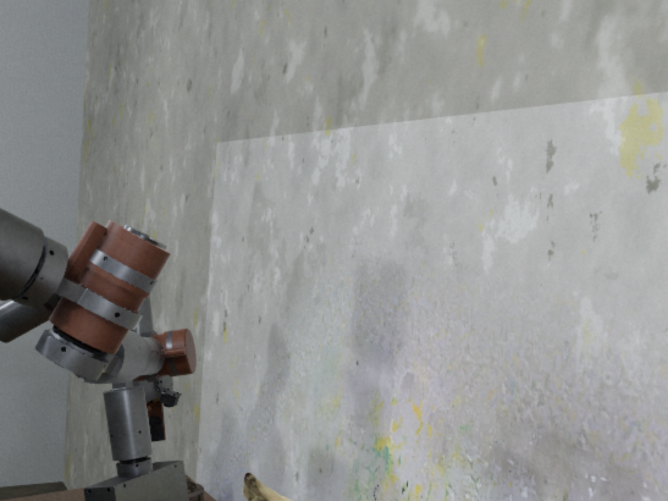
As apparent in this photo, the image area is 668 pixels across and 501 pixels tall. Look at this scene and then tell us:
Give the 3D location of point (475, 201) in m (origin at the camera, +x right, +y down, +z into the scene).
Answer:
(0.164, -0.057, 1.299)

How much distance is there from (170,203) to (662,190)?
181.9 cm

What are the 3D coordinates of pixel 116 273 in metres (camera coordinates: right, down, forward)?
(-0.199, 0.021, 1.062)

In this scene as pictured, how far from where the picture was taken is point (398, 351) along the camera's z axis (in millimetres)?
1471

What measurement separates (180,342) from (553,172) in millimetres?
501

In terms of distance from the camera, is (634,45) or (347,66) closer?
(634,45)

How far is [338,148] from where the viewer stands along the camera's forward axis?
170.6 centimetres

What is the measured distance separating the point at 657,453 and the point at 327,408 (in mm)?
786

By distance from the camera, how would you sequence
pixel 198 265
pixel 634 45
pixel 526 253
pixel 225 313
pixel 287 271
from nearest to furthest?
pixel 634 45 → pixel 526 253 → pixel 287 271 → pixel 225 313 → pixel 198 265

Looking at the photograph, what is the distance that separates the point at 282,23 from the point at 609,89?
1010 millimetres

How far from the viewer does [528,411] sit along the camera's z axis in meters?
1.167

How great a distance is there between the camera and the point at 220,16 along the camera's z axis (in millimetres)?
2353

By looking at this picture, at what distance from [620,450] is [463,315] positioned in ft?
1.101

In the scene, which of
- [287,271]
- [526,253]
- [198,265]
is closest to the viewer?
[526,253]

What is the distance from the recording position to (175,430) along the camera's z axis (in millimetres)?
2525

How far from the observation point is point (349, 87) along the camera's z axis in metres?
1.678

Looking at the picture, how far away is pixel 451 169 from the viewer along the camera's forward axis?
53.59 inches

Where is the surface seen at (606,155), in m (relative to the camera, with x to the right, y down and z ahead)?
(0.259, -0.091, 1.063)

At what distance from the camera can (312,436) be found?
1746 mm

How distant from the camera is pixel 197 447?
2.352 meters

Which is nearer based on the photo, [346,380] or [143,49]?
[346,380]

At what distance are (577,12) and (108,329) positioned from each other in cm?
55.2

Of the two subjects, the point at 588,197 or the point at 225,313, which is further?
the point at 225,313
